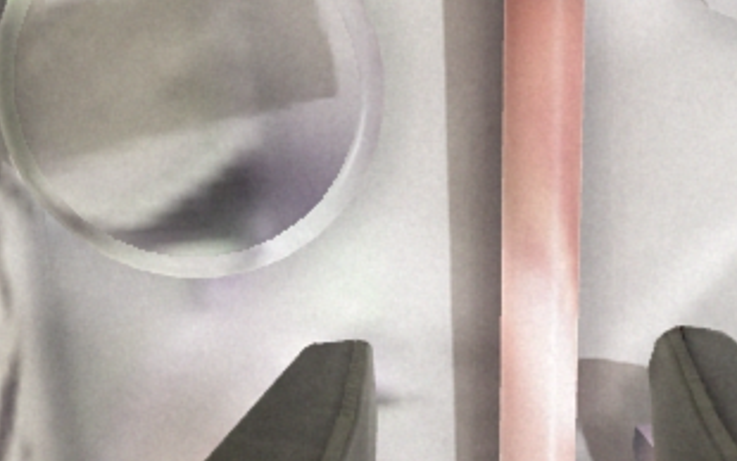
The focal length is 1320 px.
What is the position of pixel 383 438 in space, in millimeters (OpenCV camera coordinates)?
(2, 23, 146)

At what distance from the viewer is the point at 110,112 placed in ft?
0.437

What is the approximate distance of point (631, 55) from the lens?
13.4 centimetres

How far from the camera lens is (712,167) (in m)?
0.136

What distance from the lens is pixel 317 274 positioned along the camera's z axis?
0.467 feet

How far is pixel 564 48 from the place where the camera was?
125mm

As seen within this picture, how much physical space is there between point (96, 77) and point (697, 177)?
0.062 metres

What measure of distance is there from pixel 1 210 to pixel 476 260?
0.049 metres

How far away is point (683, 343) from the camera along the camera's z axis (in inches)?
3.55

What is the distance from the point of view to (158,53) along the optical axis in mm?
131

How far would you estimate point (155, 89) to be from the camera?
132mm

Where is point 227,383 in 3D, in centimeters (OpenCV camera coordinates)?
(-1.5, 1.7, 14.6)

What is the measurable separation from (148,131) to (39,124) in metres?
0.011
